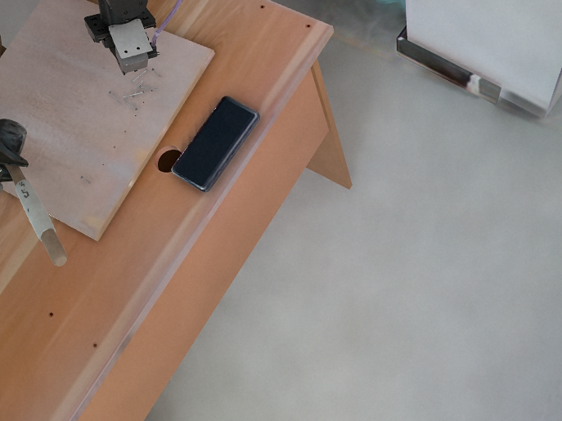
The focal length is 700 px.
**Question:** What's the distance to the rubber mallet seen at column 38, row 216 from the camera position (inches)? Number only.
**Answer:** 38.6

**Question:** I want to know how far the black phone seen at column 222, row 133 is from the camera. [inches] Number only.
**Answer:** 46.1

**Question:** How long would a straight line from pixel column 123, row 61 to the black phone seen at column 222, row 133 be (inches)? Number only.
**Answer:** 7.9

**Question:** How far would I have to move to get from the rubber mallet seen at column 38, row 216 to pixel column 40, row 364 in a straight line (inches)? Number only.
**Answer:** 10.9

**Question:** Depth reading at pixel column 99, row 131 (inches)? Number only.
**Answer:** 48.3

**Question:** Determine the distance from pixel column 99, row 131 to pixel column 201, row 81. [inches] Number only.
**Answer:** 7.9

